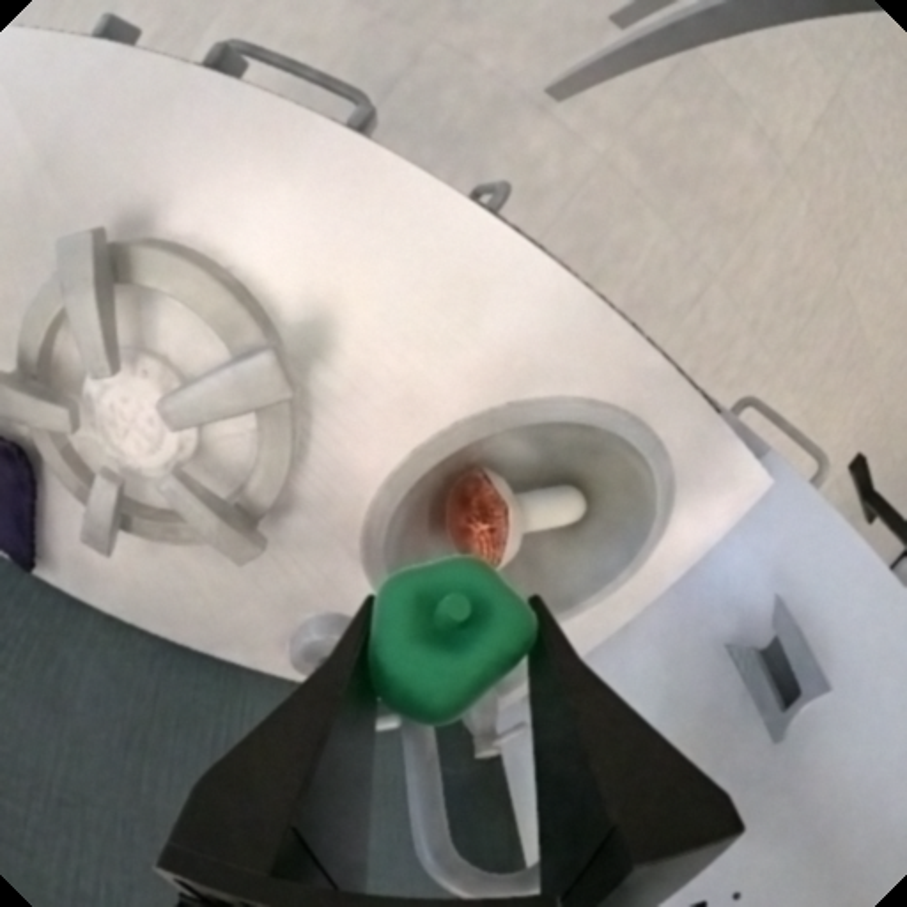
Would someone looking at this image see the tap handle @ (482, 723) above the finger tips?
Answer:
No.
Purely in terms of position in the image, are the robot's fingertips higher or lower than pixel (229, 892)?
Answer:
Higher.
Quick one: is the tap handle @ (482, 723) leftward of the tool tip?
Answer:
No.
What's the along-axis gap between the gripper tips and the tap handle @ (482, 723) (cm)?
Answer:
8.1 cm.
